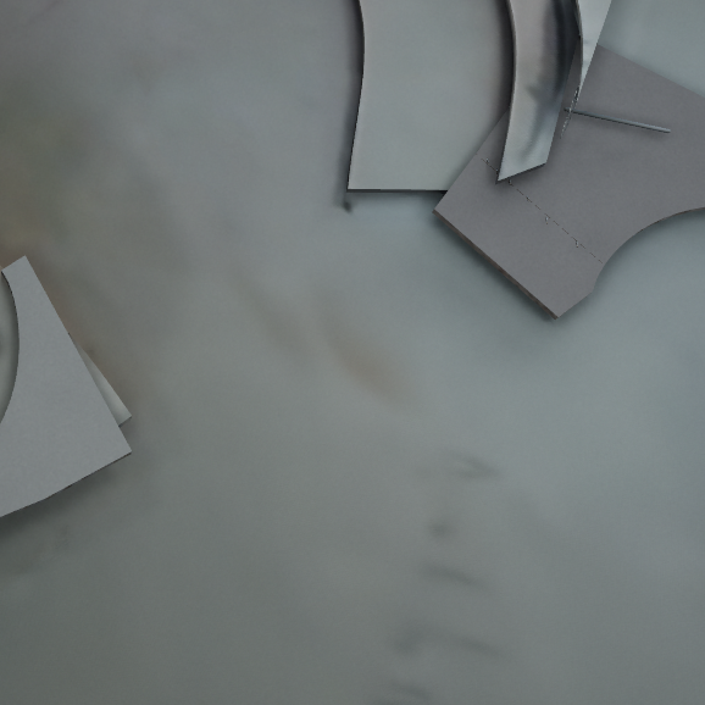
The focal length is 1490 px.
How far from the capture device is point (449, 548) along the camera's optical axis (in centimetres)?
117.4

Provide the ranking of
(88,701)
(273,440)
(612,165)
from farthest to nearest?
(612,165) → (273,440) → (88,701)

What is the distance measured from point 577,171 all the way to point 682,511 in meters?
0.298

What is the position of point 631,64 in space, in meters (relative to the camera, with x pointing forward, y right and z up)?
(1.305, 0.245, 0.254)

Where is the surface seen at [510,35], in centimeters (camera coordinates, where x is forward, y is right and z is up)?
(129.7, 13.8, 27.7)

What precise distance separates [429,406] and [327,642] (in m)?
0.204

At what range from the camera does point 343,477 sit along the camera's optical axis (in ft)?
3.849

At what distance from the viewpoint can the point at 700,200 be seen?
128.3 centimetres

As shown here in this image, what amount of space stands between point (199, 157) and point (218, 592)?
0.353 meters

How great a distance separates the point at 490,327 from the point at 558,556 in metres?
0.194

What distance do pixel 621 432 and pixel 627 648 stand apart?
0.174 m

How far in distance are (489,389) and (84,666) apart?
0.385m

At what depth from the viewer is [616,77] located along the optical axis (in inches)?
51.12

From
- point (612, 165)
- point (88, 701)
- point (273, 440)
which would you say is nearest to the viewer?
point (88, 701)

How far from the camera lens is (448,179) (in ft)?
4.093

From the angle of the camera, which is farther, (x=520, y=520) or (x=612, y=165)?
(x=612, y=165)

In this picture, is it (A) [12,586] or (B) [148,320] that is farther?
(B) [148,320]

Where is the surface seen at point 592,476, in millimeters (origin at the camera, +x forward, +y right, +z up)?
(1213, 194, -100)

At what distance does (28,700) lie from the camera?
42.72 inches

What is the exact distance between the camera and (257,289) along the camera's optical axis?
120.1 cm

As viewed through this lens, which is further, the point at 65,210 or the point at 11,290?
the point at 65,210

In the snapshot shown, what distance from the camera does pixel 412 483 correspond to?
3.879ft

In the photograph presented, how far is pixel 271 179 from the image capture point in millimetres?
1228
